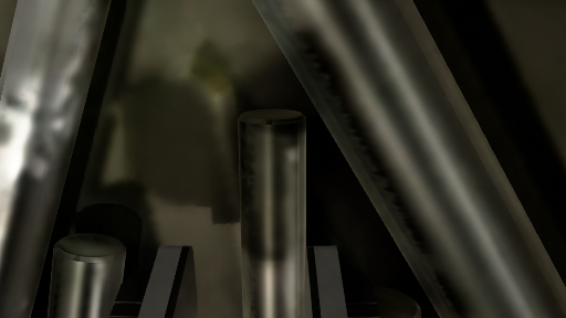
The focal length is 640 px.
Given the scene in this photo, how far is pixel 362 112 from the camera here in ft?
0.453

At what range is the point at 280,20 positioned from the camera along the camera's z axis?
0.451 ft

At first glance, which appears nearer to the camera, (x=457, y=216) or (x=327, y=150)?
(x=457, y=216)

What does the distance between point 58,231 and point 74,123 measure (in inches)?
1.52

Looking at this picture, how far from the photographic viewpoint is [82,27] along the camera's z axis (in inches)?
5.70

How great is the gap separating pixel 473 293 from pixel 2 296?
0.113 m

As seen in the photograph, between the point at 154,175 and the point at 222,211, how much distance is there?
0.021 m

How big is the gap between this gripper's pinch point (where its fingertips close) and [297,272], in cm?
2.5

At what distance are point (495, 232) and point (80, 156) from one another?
0.107 meters

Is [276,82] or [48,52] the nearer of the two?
[48,52]

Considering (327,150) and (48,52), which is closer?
(48,52)

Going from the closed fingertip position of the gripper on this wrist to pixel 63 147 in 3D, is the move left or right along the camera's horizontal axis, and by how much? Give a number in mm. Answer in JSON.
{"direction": "left", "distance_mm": 45}

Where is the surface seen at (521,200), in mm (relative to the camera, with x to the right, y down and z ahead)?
(65, 11, 174)

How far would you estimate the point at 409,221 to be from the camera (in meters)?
0.146

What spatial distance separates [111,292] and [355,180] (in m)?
0.070

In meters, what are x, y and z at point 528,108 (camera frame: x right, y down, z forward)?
(0.064, -0.013, 0.168)

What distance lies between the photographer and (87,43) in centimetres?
14.8

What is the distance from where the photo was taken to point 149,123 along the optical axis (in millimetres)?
169

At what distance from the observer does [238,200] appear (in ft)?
0.572

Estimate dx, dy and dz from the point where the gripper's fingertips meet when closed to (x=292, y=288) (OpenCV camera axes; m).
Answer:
(0.010, 0.003, 0.022)

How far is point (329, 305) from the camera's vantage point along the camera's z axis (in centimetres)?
12.4

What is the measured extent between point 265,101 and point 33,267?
7.2 centimetres

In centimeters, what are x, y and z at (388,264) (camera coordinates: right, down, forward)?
(2.9, 2.9, 17.9)

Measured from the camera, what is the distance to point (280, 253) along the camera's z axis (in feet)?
0.524
